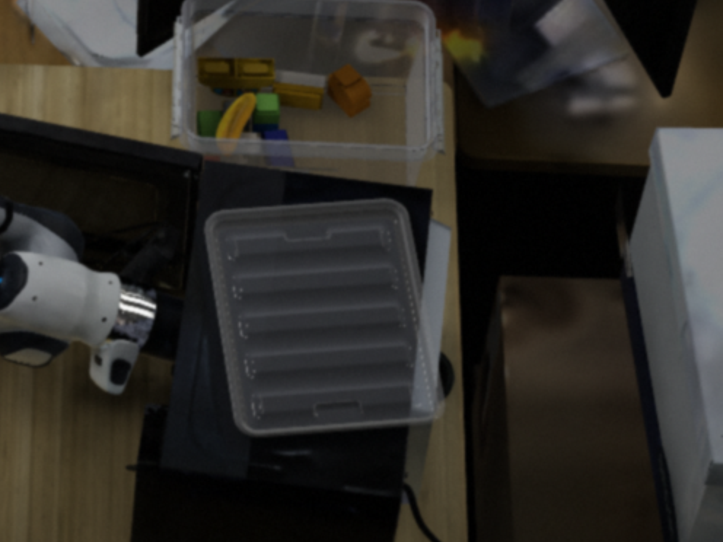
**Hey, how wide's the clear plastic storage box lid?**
0.24 m.

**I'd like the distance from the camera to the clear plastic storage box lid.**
4.36 m.

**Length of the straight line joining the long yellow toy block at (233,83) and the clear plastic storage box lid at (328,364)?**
0.62 m.

